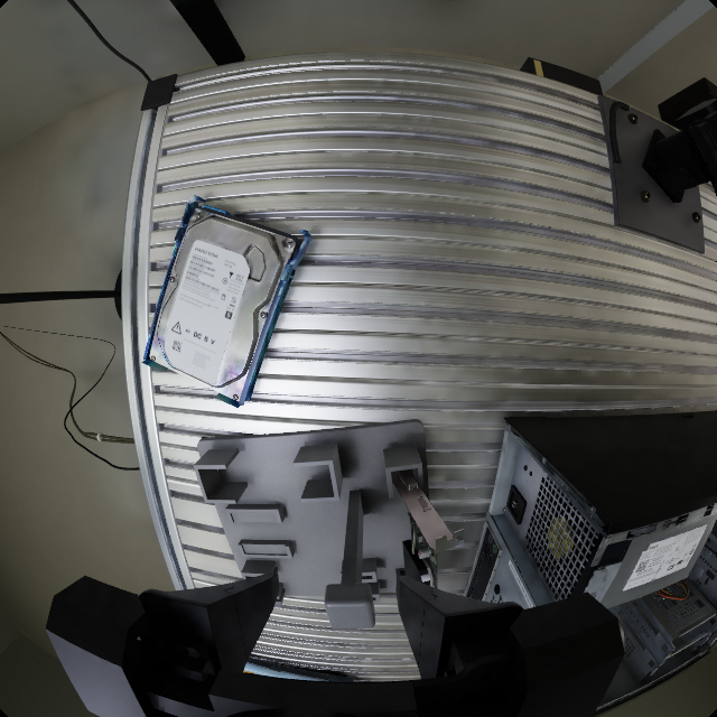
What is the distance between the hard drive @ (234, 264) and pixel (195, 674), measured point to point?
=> 265 millimetres.
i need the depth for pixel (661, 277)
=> 270 millimetres.
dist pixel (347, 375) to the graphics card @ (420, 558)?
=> 168 millimetres.
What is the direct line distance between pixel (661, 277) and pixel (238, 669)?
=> 471 millimetres.
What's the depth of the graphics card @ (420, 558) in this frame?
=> 247 millimetres.
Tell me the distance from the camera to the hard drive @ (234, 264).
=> 260 millimetres.
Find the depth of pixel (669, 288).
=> 267 millimetres.
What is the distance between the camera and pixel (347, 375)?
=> 296 millimetres.
